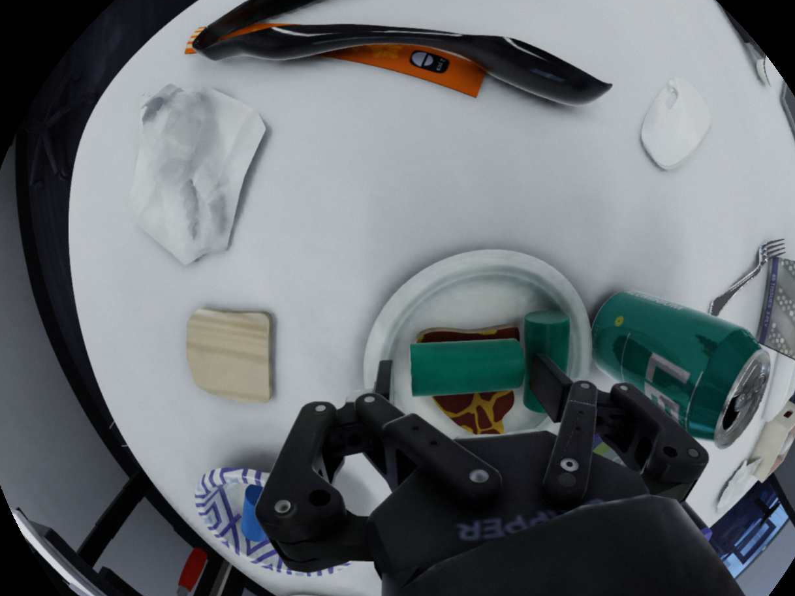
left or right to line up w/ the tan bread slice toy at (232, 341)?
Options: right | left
left
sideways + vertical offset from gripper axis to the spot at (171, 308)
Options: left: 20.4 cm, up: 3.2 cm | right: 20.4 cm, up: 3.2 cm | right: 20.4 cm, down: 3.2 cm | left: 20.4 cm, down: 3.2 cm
left: 20.4 cm, up: 3.2 cm
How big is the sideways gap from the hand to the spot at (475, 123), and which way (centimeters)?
right: 1.2 cm
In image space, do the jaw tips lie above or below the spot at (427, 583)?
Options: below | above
above
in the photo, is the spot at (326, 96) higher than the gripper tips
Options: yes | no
yes
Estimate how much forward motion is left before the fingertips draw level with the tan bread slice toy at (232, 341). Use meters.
0.016 m
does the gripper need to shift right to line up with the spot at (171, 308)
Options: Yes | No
No
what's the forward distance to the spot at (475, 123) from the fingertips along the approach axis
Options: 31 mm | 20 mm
31 mm
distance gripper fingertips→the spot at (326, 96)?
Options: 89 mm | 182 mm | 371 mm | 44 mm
182 mm
